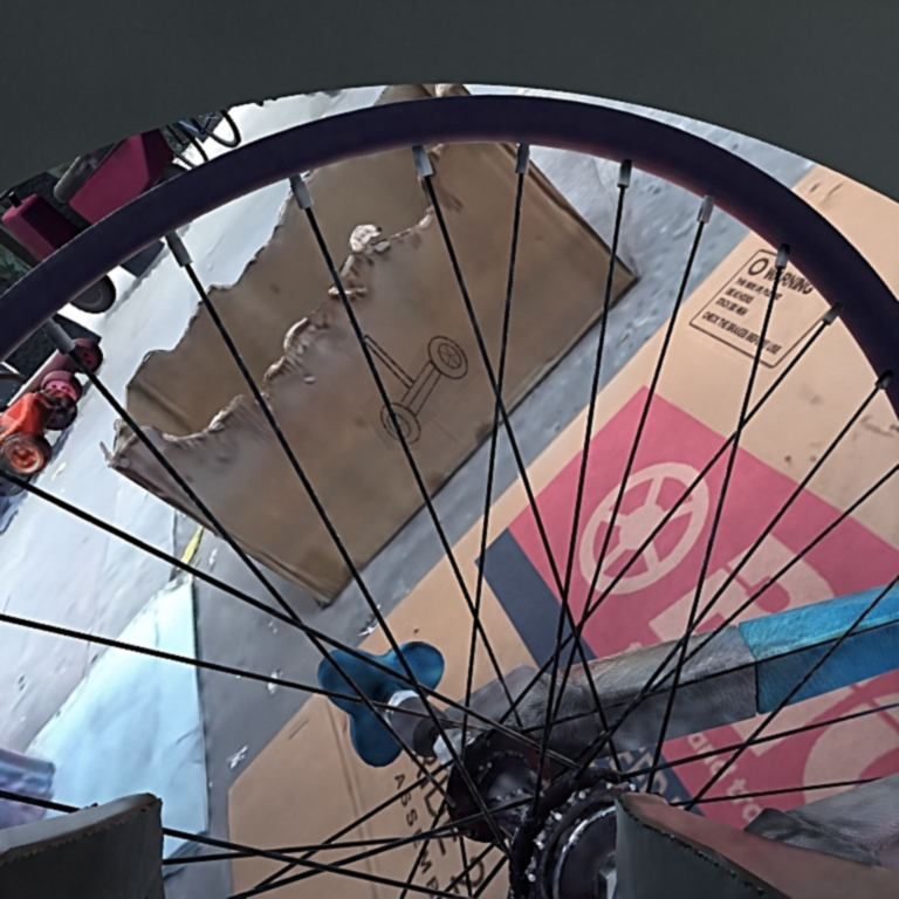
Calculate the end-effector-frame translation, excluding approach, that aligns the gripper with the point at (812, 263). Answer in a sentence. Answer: To face the point at (812, 263) head-on, the hand should translate 0.155 m to the right and 0.084 m up.
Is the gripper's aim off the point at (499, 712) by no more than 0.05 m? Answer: no
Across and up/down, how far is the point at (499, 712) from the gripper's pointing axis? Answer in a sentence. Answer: In gripper coordinates, pointing the fingers straight at the point at (499, 712) calls for a shift of 0.029 m to the right and 0.116 m down.
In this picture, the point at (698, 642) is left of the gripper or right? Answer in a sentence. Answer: Relative to the gripper, the point at (698, 642) is on the right.
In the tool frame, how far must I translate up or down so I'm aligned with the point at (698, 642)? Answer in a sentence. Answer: The up/down move of the end effector in its own frame that lines it up with the point at (698, 642) is 0.101 m down.
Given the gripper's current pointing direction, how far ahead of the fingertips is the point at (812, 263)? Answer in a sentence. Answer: Along the gripper's pointing direction, the point at (812, 263) lies ahead of the fingertips by 0.294 m.
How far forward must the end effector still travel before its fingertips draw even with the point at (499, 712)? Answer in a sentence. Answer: Projected onto the approach axis, the distance from the fingertips to the point at (499, 712) comes to 0.316 m.
